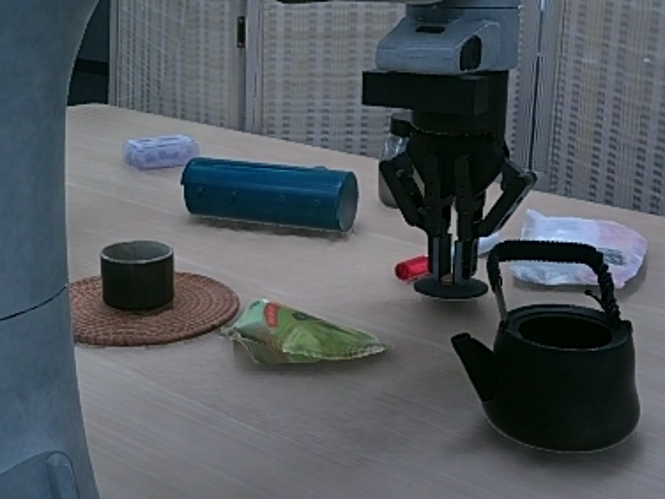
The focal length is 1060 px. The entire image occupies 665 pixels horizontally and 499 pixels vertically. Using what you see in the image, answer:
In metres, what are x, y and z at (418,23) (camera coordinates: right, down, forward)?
(0.064, -0.167, 0.783)

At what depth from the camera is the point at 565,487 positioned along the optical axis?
600mm

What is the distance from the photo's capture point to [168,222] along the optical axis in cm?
110.4

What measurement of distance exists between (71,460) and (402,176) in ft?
1.608

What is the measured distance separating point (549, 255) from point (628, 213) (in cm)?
49.6

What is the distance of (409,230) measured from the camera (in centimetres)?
108.4

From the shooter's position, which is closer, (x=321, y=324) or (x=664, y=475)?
(x=664, y=475)

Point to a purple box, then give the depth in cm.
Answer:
(174,153), 133.9 cm

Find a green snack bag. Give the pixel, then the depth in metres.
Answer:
(287, 344), 0.734 metres

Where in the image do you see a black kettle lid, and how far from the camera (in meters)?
(476, 289), 0.855 meters

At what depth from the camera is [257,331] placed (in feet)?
2.402

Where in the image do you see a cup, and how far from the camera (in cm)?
(122, 268), 81.5 cm

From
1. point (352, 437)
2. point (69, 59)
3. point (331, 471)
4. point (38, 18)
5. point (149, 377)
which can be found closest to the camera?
point (38, 18)

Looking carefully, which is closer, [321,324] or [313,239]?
[321,324]

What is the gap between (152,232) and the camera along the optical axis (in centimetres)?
106.6

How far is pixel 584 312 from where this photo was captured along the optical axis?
2.222ft

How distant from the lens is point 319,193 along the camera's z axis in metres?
1.044

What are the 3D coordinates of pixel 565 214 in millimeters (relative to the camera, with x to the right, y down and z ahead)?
(252, -37, 1150)

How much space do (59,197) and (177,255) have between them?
57.0 centimetres

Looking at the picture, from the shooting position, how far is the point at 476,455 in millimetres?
634

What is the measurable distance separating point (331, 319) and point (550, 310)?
0.215 m

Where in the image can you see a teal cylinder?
[276,190]
